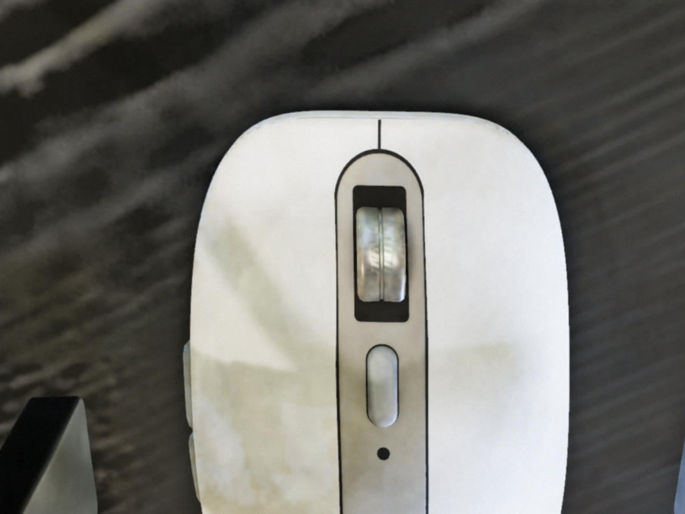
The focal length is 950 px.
Prompt: Please verify whether the lens is less than 7 cm from the spot at pixel (407, 312).
Options: No | Yes
Response: No

Prompt: Please give distance of the spot at pixel (407, 312) from the spot at pixel (174, 214).
Options: 9.0 cm | 4.7 cm
Response: 4.7 cm

Prompt: Between the spot at pixel (413, 11) and the spot at pixel (635, 433), which is at greater depth?
Options: the spot at pixel (413, 11) | the spot at pixel (635, 433)
Response: the spot at pixel (635, 433)

Prompt: Along the viewing direction, how far away is the spot at pixel (26, 148)?
Options: 31.9 cm | 135.9 cm | 65.8 cm | 15.4 cm
Response: 15.4 cm

